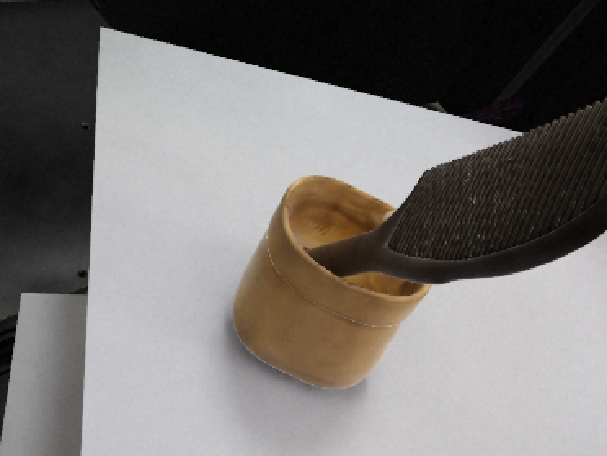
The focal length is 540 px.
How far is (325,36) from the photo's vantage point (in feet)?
4.789

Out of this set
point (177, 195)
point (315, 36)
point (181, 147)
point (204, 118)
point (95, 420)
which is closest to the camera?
point (95, 420)

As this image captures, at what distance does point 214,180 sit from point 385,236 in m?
0.168

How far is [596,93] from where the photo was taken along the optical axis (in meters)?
1.441

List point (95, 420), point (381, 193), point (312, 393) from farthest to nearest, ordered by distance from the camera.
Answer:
point (381, 193)
point (312, 393)
point (95, 420)

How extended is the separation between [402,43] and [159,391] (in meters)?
1.445

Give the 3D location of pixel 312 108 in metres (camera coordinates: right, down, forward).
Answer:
(0.005, -0.094, 0.450)

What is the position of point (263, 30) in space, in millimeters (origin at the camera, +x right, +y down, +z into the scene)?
(-107, -488, 1402)

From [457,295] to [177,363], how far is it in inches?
8.01

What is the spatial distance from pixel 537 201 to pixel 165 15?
133.0 cm

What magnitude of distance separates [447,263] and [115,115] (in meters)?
0.261

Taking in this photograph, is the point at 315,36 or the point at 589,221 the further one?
the point at 315,36

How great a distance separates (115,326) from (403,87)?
1.564m

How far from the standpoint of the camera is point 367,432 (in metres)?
0.271

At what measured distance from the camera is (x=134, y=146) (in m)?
0.333

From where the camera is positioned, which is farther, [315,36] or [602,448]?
[315,36]

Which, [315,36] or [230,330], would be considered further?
[315,36]

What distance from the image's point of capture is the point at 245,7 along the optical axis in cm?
133.9

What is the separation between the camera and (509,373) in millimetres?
345

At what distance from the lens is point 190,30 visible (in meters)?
1.350

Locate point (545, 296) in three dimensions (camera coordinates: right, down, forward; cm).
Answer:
(17.1, 5.0, 41.5)

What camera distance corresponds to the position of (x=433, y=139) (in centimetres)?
49.9

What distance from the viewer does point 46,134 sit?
0.620m
